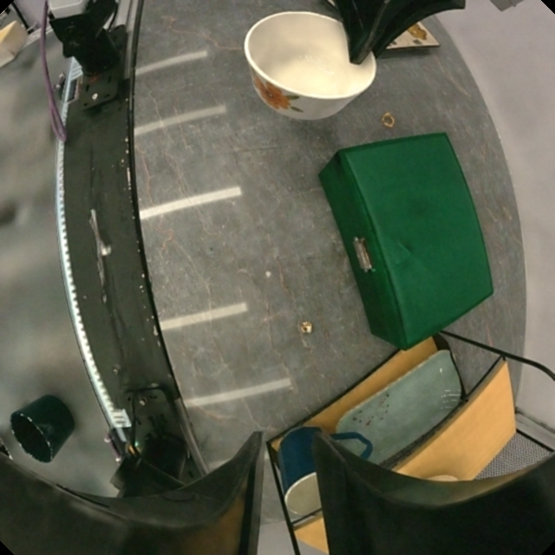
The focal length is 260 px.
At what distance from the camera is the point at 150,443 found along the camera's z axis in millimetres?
271

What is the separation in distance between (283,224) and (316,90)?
0.546 feet

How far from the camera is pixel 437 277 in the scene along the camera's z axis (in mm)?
262

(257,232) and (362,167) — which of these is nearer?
(362,167)

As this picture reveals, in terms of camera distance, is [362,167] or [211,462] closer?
[362,167]

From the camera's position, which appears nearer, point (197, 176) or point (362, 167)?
point (362, 167)

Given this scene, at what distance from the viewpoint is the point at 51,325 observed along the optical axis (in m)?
0.28

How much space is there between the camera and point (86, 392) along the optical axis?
11.62 inches

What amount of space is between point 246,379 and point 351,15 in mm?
427

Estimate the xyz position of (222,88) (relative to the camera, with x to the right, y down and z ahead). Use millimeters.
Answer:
(-79, -271, 306)

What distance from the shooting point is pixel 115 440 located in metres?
0.31

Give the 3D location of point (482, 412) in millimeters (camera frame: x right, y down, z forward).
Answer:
(218, 143, 194)

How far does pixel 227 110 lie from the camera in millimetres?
309

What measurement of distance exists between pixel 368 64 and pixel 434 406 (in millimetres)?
473

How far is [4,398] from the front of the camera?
26.8cm

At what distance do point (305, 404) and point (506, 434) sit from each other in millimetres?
295

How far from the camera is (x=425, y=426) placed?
0.33m
